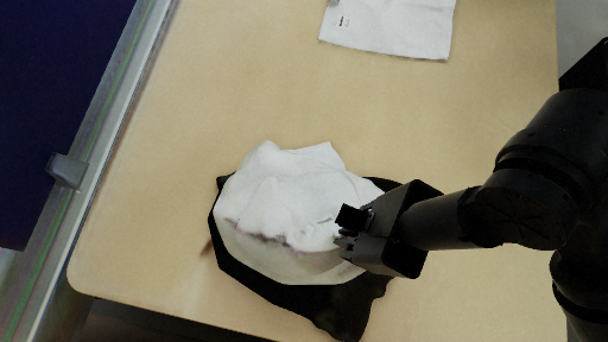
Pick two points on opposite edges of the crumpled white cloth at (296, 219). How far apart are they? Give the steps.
Physical span ~ 18.1 cm
Edges: (281, 275), (310, 173)
Span in pixels = sqrt((310 - 281)**2 + (275 - 173)**2) = 106 px
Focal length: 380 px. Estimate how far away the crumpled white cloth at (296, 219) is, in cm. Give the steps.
Distance = focal length * physical span / span in pixels = 380 * 18.1 / 106 = 64.9 cm
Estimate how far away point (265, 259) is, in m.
0.62
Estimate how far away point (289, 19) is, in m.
0.91
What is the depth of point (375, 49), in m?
0.87
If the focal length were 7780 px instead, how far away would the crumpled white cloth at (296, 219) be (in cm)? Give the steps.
Distance = focal length * physical span / span in pixels = 7780 * 18.1 / 106 = 1328.5 cm
